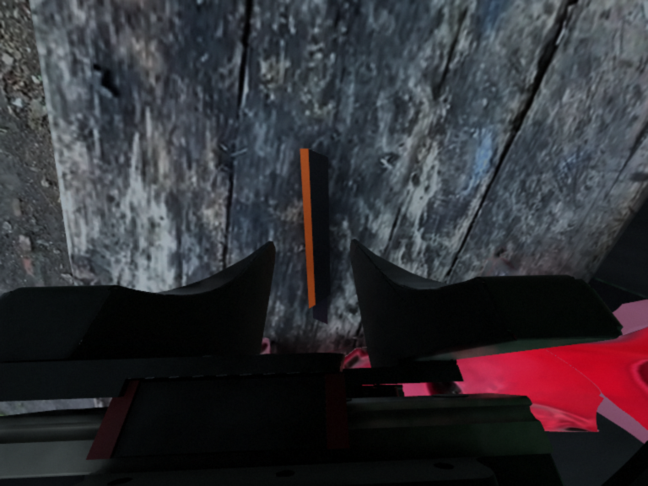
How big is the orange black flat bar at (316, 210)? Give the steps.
True size ≈ 15.1 cm
Edge pixels: (313, 150), (323, 322)
Size in the image = √((323 − 313)² + (322 − 150)²) = 172 px
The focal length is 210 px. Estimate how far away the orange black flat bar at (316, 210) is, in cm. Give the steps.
Distance from the camera = focal length × true size ÷ size in the image = 210 × 15.1 ÷ 172 = 18.4 cm
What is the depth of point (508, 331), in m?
0.032
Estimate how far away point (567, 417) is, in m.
0.162
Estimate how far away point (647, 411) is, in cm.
13.1
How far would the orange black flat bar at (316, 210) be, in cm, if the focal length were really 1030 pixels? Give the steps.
Distance from the camera = focal length × true size ÷ size in the image = 1030 × 15.1 ÷ 172 = 90.4 cm
